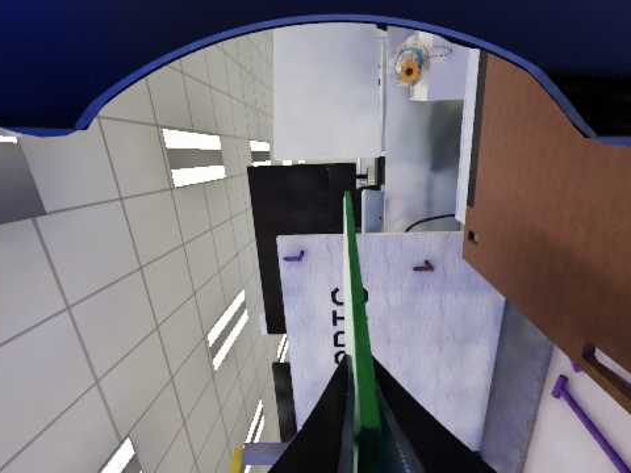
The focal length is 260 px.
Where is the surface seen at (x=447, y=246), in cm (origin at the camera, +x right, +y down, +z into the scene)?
(18.2, 1.3, 34.5)

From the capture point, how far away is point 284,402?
89.7 centimetres

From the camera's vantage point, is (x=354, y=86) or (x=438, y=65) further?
(x=354, y=86)

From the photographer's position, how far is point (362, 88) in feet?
1.922

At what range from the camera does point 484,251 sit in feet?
0.739

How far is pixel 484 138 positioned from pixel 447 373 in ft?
1.200

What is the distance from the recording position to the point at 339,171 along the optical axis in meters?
0.698

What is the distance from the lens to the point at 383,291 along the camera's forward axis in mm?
377

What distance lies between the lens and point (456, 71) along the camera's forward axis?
0.348m

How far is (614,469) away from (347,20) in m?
0.401

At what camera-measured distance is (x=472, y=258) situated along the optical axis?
25.0 centimetres

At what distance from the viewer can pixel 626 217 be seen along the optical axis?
10.0 cm

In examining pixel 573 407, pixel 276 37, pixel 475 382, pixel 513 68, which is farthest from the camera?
pixel 276 37

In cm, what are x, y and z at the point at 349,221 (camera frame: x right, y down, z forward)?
(2.2, -1.0, 16.8)

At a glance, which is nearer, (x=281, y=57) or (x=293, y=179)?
(x=281, y=57)

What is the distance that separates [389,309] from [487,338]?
15.8cm

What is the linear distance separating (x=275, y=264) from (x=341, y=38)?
0.607m
